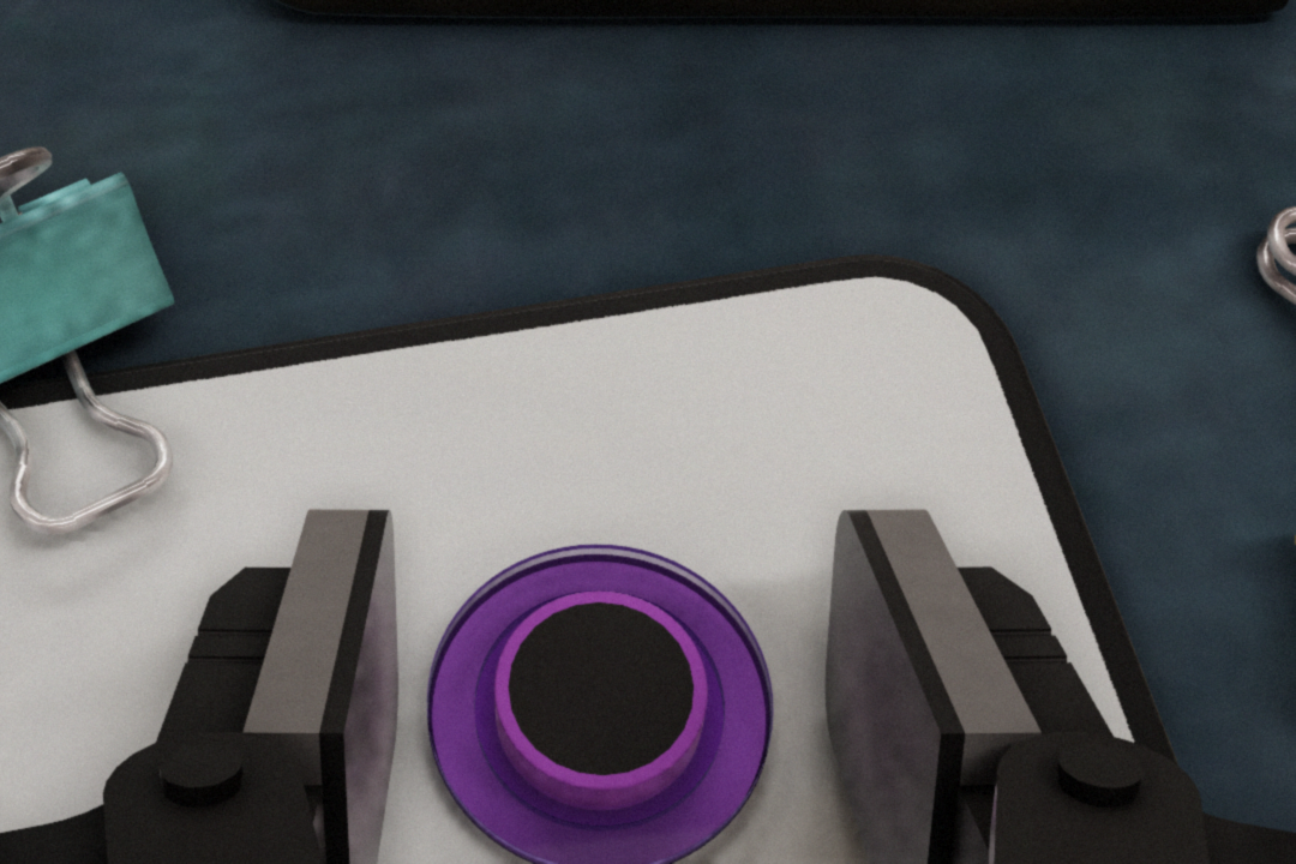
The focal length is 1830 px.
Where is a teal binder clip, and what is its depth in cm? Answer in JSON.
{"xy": [106, 275], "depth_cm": 17.7}
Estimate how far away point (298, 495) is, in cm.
17.3
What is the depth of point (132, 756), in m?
0.115
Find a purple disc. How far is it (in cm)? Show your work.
Location: (597, 719)
Edge pixels: (427, 703), (772, 703)
Size in the image = 772 - 427 = 345 px
Real size ≈ 3.0 cm
Distance from the camera = focal length * real size / size in the image = 1830 * 3.0 / 345 = 15.9 cm
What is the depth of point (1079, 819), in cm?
10.9
